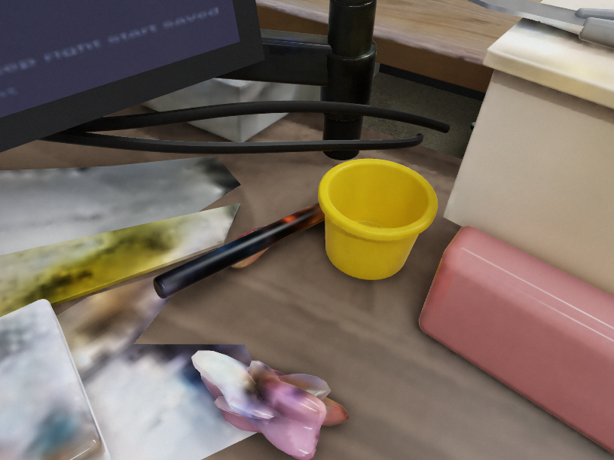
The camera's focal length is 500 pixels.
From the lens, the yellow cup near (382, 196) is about 38.6 centimeters away.
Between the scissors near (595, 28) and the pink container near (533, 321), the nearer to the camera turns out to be the scissors.
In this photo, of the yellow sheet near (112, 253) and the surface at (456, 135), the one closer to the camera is the yellow sheet near (112, 253).
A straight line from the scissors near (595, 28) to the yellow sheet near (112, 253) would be 31.9 centimeters long.
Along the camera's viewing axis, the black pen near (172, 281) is 30.7 centimeters out.
